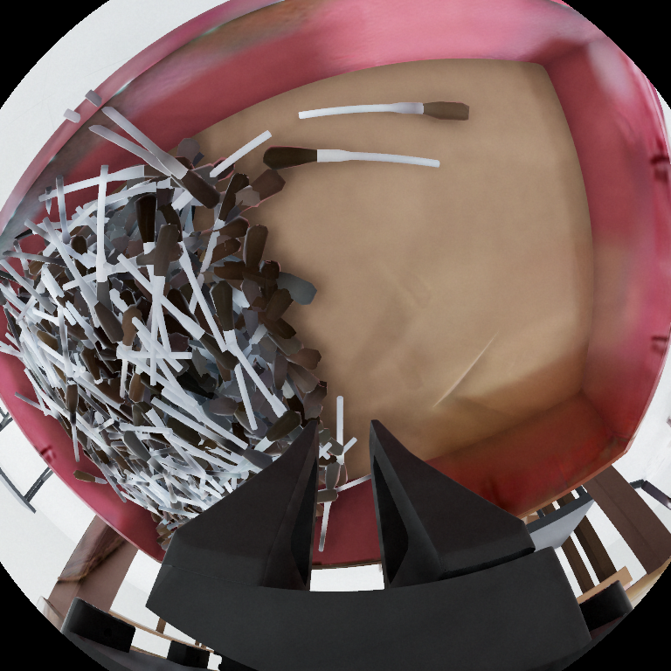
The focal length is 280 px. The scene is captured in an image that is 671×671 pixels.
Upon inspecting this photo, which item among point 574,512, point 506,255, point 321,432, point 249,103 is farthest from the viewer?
point 574,512

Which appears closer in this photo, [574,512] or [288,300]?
[288,300]

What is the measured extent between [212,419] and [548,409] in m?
0.176

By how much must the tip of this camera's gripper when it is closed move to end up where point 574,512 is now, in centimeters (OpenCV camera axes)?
(52.3, 35.0, 25.2)

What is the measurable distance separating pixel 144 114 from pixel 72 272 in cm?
6.0

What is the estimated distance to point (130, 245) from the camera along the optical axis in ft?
0.256

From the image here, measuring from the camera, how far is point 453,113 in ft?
0.216

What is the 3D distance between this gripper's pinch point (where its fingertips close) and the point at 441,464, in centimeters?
6.7

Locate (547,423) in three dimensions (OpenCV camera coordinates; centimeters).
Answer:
(12.1, 5.0, 12.1)

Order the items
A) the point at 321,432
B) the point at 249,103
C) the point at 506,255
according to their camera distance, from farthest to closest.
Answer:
the point at 321,432 > the point at 506,255 > the point at 249,103

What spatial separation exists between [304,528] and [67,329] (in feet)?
0.415

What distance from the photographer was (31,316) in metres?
0.081

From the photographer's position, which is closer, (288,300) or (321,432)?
(288,300)

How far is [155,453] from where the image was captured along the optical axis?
0.108 m

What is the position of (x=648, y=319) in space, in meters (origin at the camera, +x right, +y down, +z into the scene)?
(0.140, -0.007, 0.067)

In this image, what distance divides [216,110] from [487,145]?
0.309 ft

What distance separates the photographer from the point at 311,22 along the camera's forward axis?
3.6 cm

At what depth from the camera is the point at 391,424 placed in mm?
126

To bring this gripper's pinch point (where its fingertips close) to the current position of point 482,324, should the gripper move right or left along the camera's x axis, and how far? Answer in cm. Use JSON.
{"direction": "right", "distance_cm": 5.7}

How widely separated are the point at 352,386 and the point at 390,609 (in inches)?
3.65

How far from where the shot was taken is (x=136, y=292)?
8.6 cm

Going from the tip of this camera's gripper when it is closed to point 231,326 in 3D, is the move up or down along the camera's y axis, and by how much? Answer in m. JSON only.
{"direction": "up", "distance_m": 0.043}

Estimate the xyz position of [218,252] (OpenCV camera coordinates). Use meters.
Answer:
(-0.039, -0.028, 0.086)

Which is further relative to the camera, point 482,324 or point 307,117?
point 482,324

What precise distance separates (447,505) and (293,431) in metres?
0.073

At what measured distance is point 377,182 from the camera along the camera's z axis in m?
0.082

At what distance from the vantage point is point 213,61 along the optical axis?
0.133 ft
